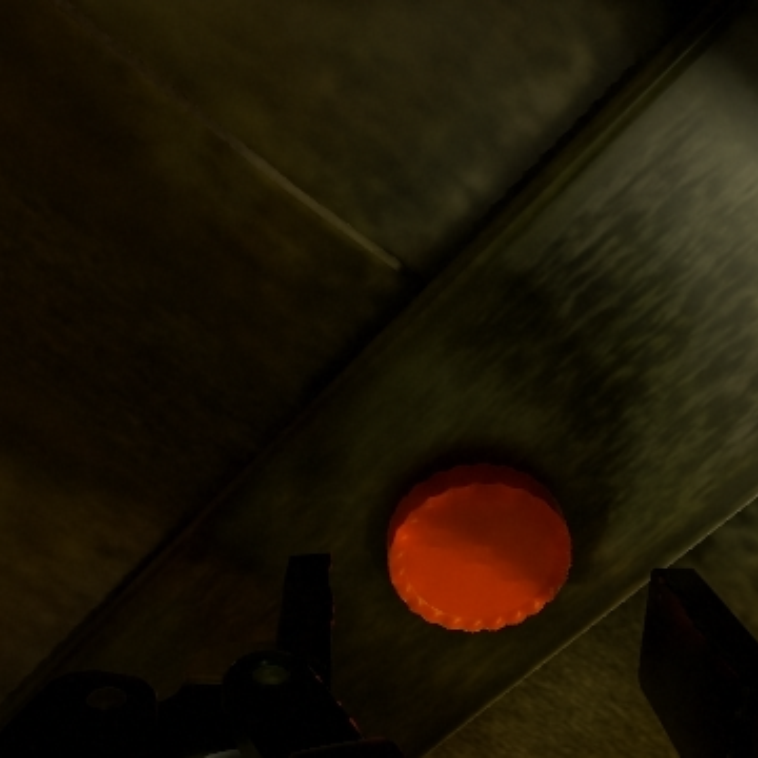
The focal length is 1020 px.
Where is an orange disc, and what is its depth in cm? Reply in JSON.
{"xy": [495, 519], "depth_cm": 17.2}
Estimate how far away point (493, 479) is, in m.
0.170
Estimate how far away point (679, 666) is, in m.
0.150
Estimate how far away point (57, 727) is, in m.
0.107
